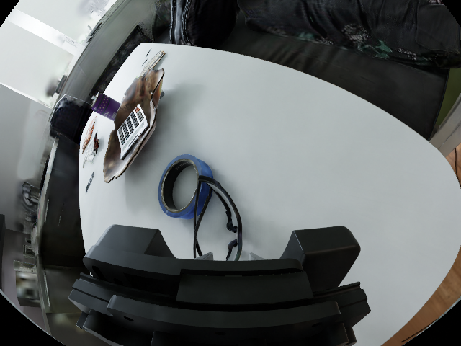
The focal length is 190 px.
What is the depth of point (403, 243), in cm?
11.9
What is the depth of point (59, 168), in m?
1.143
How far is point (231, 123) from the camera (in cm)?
27.6
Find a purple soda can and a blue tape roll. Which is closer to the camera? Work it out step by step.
Purple soda can: pixel (109, 109), depth ≈ 49.1 cm
Blue tape roll: pixel (168, 171), depth ≈ 28.6 cm
Depths: 28.6 < 49.1
Closer to the camera: blue tape roll
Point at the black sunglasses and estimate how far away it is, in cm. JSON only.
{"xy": [235, 245], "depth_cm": 20.3}
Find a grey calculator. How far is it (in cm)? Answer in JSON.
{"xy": [129, 129], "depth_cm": 40.5}
